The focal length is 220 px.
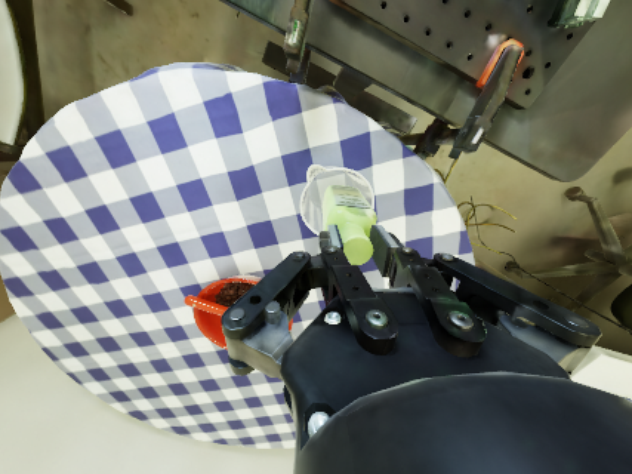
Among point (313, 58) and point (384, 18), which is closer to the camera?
point (384, 18)

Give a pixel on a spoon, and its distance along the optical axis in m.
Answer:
(196,304), 0.331 m

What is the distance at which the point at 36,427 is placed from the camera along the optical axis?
1.998ft

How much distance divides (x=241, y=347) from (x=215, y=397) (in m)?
0.63

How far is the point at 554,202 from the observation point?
1.17 meters

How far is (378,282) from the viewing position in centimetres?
40.8

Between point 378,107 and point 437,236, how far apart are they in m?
0.70

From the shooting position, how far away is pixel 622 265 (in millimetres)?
1110

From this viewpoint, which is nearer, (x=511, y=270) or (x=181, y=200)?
(x=181, y=200)

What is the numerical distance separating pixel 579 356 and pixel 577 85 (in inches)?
13.37

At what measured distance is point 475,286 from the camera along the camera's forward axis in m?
0.11

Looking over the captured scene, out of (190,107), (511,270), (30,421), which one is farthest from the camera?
(511,270)

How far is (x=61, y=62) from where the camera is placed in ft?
2.66

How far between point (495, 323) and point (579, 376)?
2.370ft

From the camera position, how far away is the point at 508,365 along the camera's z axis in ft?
0.23

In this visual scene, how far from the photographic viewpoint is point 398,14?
22.2 cm

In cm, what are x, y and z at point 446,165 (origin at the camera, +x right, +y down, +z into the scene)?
(57.7, -32.6, 106.5)

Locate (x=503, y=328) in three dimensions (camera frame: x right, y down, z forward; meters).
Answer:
(0.070, 0.034, 0.090)
